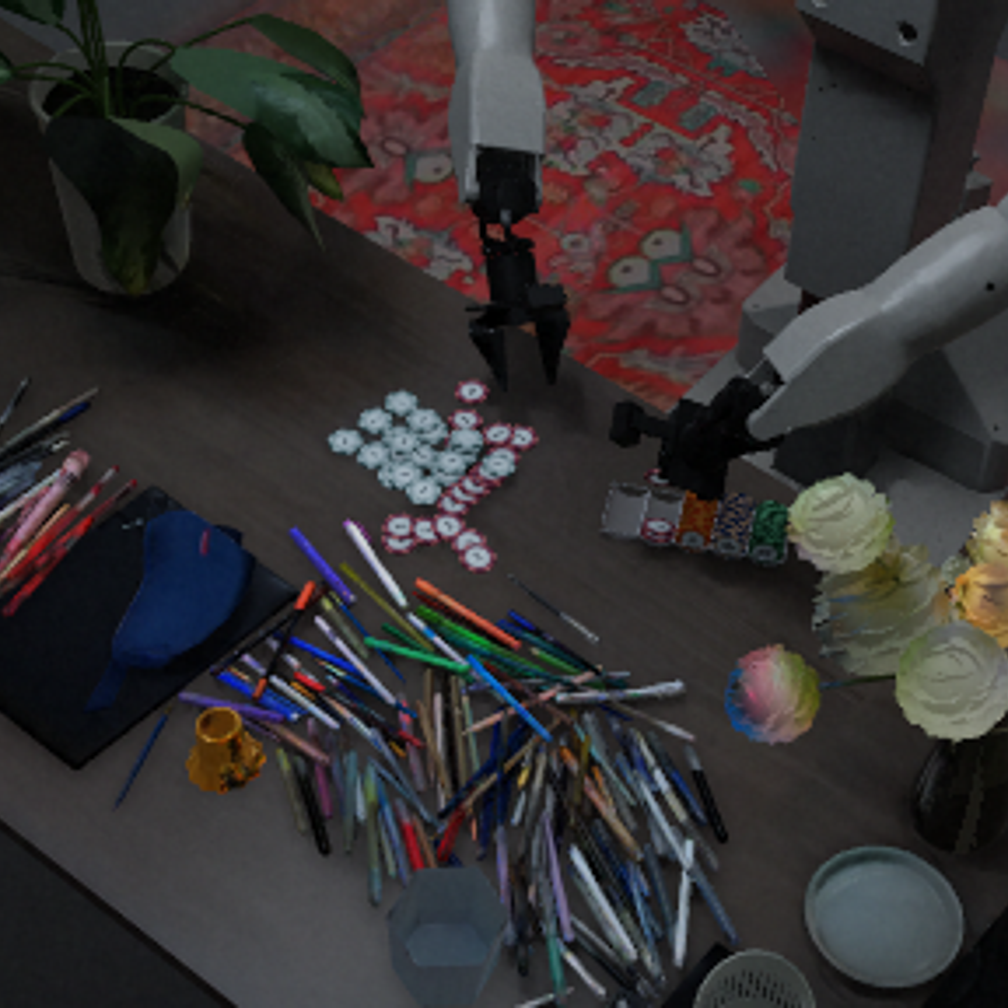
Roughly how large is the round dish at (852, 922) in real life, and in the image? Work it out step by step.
True size ≈ 15.5 cm
Edge pixels: (805, 917), (962, 917)
Size in the image = 962 − 805 = 157 px
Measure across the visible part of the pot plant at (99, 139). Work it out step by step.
True size ≈ 29.0 cm
Edge pixels: (88, 283), (107, 42)
Size in the image = √((107 − 88)² + (283 − 42)²) = 242 px
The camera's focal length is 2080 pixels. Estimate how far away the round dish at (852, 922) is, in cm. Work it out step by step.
Distance = focal length × true size ÷ size in the image = 2080 × 15.5 ÷ 157 = 205.4 cm
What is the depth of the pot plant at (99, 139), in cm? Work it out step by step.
Distance = focal length × true size ÷ size in the image = 2080 × 29.0 ÷ 242 = 249.3 cm
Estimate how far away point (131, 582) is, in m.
2.227
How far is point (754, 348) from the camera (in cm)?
322.5
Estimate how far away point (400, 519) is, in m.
2.327
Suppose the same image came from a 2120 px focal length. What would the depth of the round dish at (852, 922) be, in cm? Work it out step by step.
Distance = focal length × true size ÷ size in the image = 2120 × 15.5 ÷ 157 = 209.3 cm
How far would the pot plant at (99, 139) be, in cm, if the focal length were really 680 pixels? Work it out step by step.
Distance = focal length × true size ÷ size in the image = 680 × 29.0 ÷ 242 = 81.5 cm
